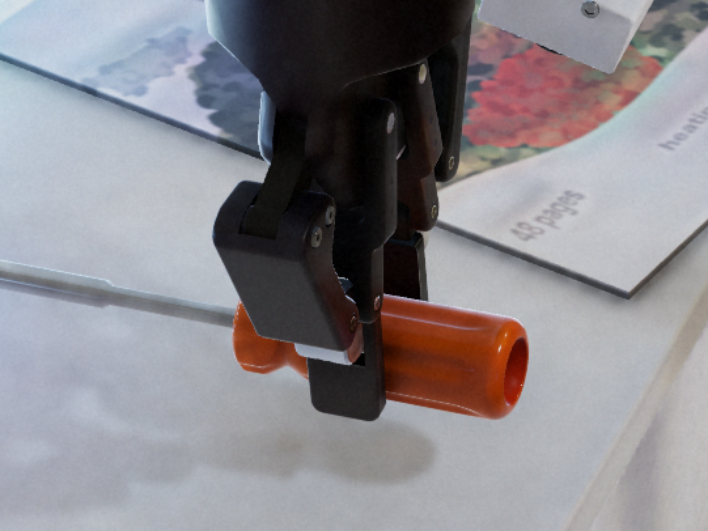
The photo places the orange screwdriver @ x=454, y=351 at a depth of 1007 mm.
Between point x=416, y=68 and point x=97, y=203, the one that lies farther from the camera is point x=97, y=203.
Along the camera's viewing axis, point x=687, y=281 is 1120 mm out.
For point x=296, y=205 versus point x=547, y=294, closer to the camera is point x=296, y=205.
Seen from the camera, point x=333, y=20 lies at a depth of 920 mm.
